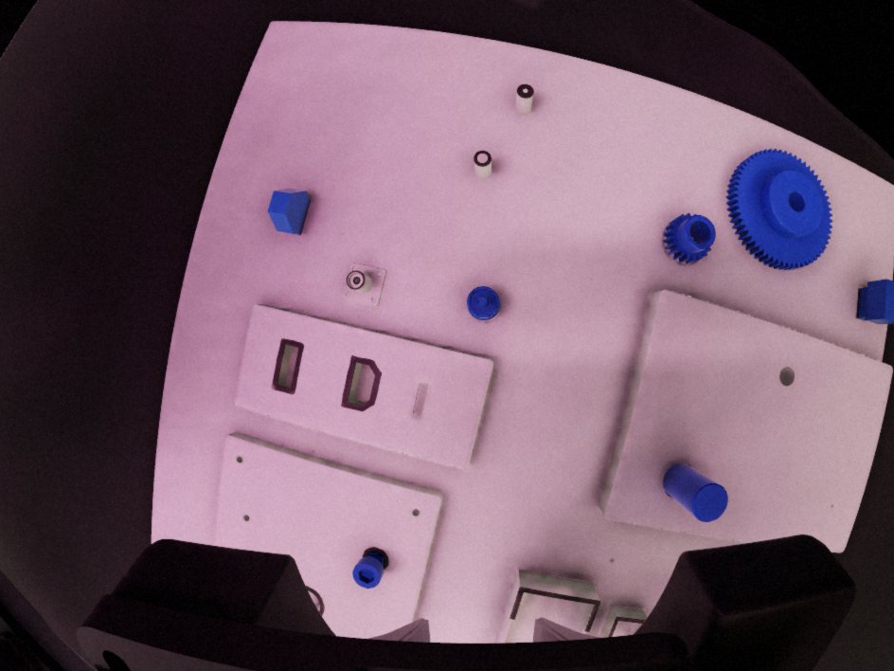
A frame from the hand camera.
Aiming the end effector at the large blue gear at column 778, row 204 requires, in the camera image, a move up.
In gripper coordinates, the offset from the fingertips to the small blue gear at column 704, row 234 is 10 cm right, 11 cm up and 11 cm forward.
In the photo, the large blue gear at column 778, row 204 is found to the right of the gripper.
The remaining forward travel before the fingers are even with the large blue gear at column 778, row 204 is 11 cm.
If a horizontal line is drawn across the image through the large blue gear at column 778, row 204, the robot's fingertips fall below it.
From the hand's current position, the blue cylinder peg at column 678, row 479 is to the right.
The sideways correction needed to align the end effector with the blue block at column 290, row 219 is 9 cm left.
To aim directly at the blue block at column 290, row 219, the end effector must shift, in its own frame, up.
